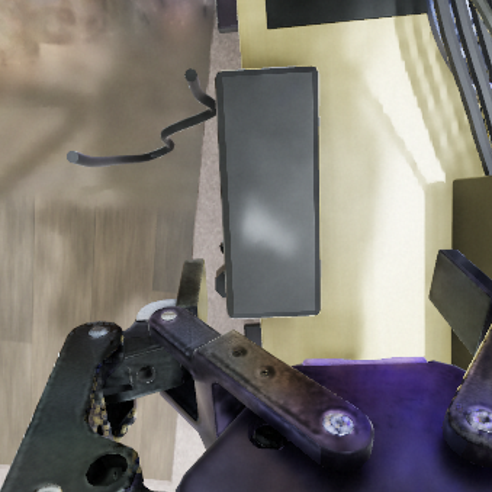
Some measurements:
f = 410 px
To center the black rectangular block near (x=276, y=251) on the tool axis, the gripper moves 0.4 cm left and 3.4 cm down.
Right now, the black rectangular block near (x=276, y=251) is 10.1 cm from the gripper tips.
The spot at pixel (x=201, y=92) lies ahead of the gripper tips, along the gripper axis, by 22.7 cm.
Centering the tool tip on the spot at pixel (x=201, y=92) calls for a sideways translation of 5.9 cm left.
